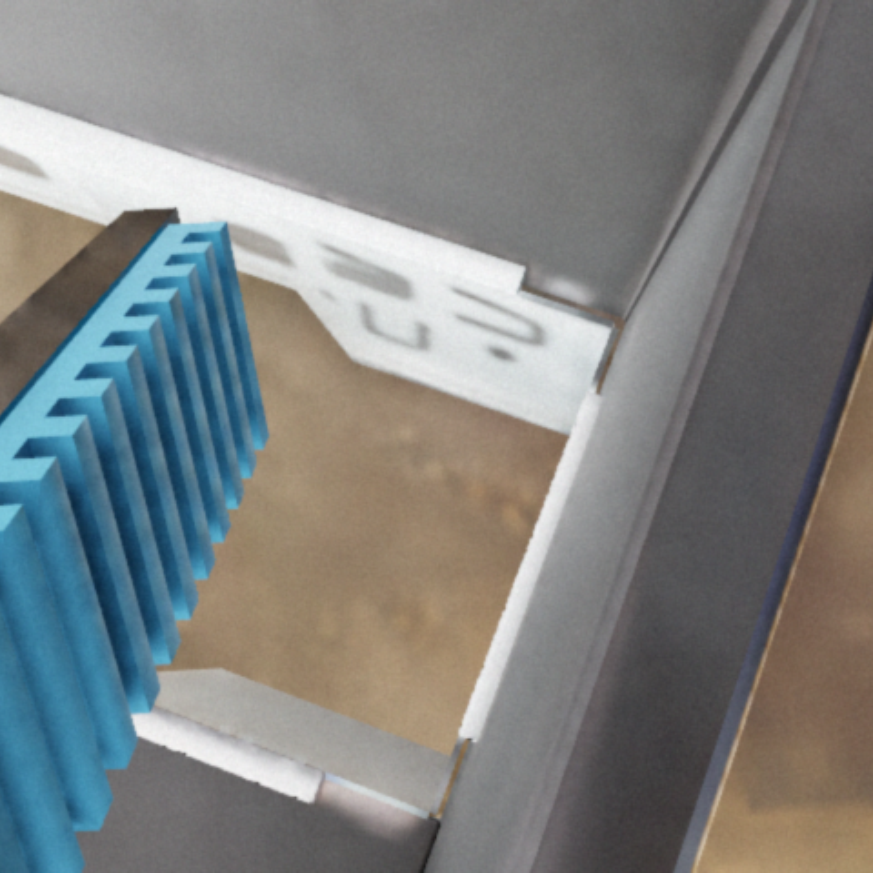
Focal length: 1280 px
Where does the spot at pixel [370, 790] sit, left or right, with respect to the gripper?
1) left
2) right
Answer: 1
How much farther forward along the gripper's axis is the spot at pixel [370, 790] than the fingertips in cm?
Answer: 1.1cm
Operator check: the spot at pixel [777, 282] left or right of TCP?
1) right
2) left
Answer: 1
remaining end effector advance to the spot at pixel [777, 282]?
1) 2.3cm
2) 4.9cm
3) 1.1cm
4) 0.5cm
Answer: 1
